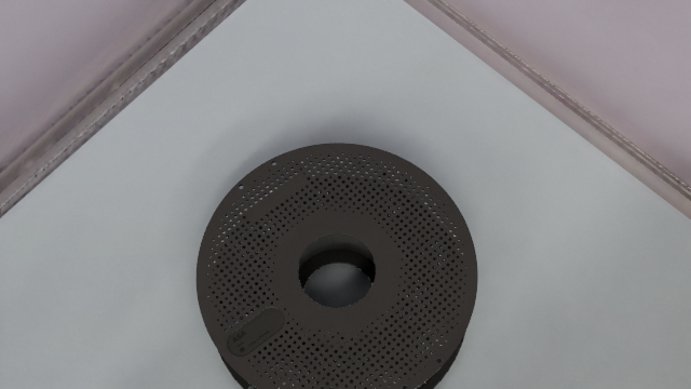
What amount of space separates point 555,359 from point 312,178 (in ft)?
0.746

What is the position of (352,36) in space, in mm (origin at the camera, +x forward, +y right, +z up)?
(902, 6, 135)

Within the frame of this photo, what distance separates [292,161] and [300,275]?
9.3 cm

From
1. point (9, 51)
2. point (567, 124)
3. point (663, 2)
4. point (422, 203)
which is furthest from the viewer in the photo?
point (567, 124)

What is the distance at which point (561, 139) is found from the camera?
86.2 centimetres

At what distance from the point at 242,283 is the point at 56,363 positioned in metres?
0.166

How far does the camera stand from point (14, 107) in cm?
87.7

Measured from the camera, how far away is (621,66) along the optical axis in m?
0.811

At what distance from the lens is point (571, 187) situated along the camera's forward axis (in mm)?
846

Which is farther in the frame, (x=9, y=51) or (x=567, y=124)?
(x=567, y=124)

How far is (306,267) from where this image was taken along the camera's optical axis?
0.819 meters

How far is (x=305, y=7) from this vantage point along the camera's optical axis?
91.4cm

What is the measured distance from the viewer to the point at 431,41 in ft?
2.950

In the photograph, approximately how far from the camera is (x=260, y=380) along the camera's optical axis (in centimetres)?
72.2

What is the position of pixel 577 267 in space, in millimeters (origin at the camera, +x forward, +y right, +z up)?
(820, 180, -57)

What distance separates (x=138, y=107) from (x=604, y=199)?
0.388 meters
